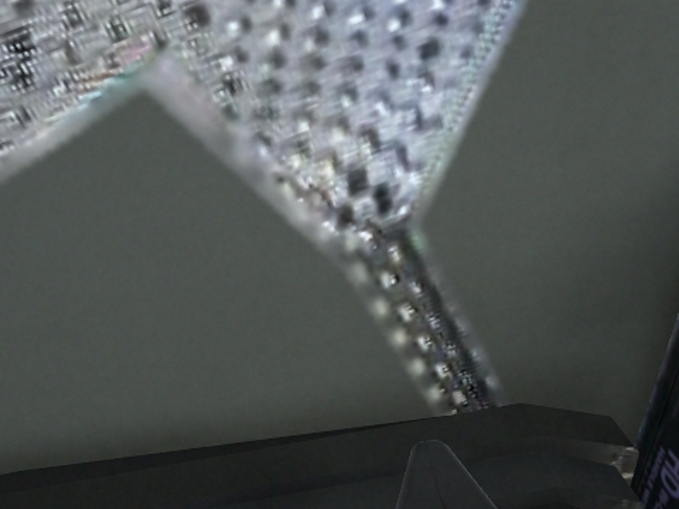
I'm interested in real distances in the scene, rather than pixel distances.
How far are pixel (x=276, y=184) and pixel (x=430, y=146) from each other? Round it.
Approx. 3 cm.
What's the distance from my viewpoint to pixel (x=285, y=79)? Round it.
Approx. 12 cm.
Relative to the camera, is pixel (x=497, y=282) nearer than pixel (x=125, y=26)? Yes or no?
No.
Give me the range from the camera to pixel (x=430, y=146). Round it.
Approx. 13 cm.
